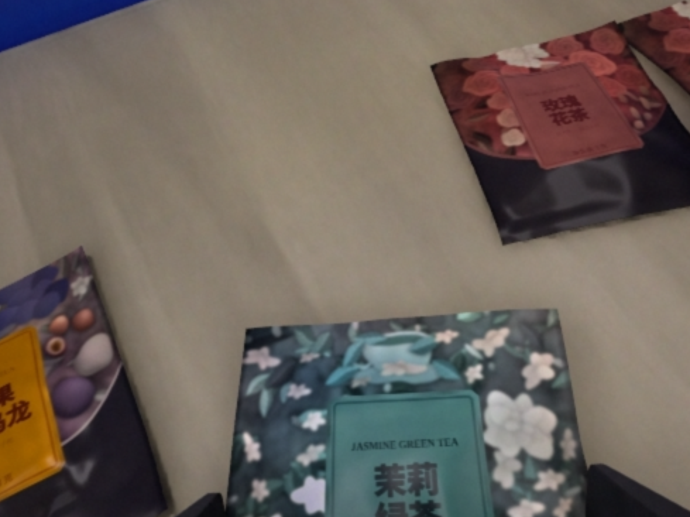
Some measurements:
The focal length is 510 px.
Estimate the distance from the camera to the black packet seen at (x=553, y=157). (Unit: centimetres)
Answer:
17.9 cm from the camera.
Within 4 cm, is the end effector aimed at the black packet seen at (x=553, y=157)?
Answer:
nope
